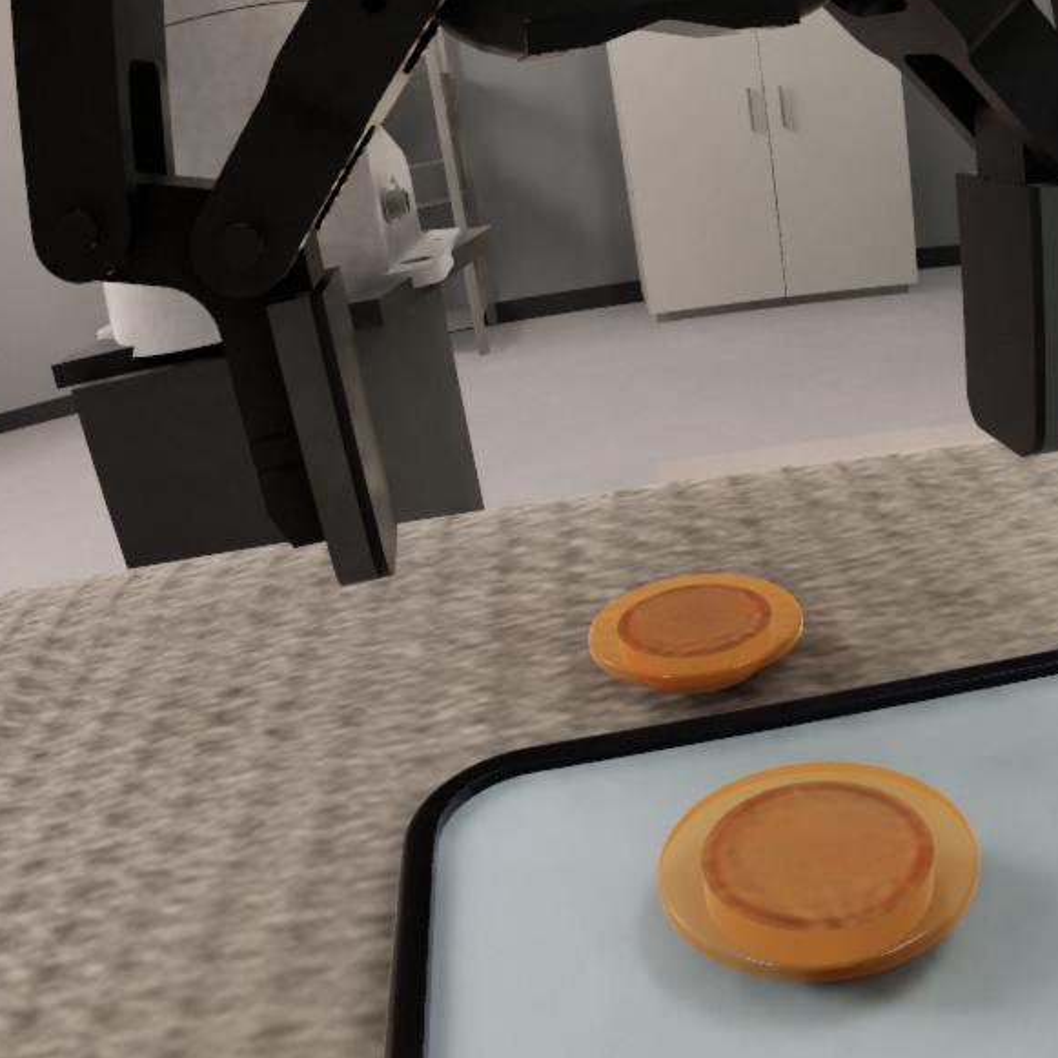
Q: Would you say the small orange disc at (736, 625) is wider than 0.04 m?
A: nope
Q: Checking: how far is the small orange disc at (736, 625) from my camera right now, in meters? Just the number.
A: 0.151
